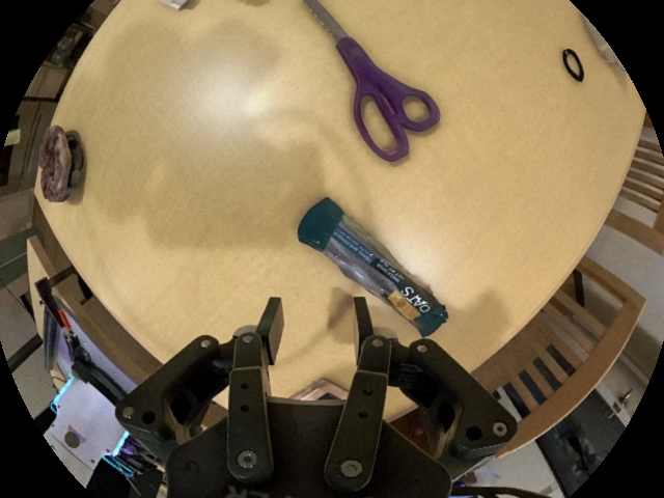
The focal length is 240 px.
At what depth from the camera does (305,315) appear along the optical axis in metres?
0.232

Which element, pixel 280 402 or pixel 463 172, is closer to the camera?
pixel 280 402

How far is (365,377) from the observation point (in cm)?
7.1

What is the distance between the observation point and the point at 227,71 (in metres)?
0.154

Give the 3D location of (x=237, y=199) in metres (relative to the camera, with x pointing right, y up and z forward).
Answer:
(-0.083, 0.043, 0.193)

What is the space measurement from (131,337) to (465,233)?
204.0 cm

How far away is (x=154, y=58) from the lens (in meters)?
0.138

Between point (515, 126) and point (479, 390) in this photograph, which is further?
point (515, 126)

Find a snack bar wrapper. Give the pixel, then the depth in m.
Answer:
(427,314), 0.202 m

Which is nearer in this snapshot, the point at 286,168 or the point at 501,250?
the point at 286,168

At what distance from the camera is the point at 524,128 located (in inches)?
6.61

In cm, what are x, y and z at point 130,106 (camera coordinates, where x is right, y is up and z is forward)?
(-21.5, 15.2, 15.4)

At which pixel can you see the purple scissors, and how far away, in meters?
[352, 58], 0.147 meters

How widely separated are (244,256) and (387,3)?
0.282 metres

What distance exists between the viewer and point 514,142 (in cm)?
17.4

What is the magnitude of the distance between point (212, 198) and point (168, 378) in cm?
16.4

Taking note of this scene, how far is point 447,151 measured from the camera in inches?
7.11

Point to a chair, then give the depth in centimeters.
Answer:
[532,425], 26.2 centimeters

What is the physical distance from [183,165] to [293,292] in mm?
161

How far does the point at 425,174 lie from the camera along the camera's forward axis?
0.616 ft
